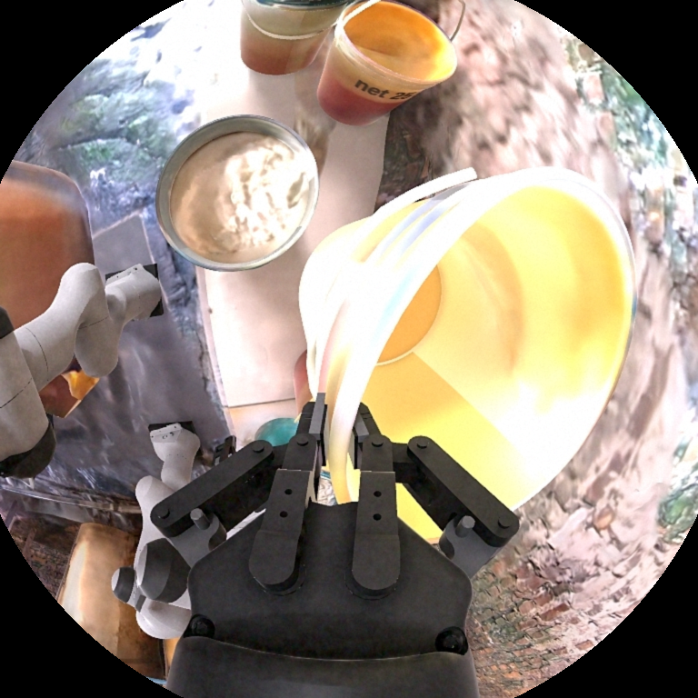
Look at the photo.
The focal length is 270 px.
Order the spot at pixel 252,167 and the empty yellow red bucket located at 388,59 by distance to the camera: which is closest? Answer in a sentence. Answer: Out of the spot at pixel 252,167 and the empty yellow red bucket located at 388,59, closest to the camera is the spot at pixel 252,167.
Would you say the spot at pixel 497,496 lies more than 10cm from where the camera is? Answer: yes
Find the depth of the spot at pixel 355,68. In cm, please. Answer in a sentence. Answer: Seen from the camera, the spot at pixel 355,68 lies at a depth of 35.9cm.
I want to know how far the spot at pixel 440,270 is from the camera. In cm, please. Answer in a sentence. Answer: The estimated depth of the spot at pixel 440,270 from the camera is 49.4cm.
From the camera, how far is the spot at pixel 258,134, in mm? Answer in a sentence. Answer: Looking through the camera, the spot at pixel 258,134 is about 392mm away.
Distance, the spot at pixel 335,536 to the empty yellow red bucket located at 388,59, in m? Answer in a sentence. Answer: The 3D distance between the spot at pixel 335,536 and the empty yellow red bucket located at 388,59 comes to 1.069m.
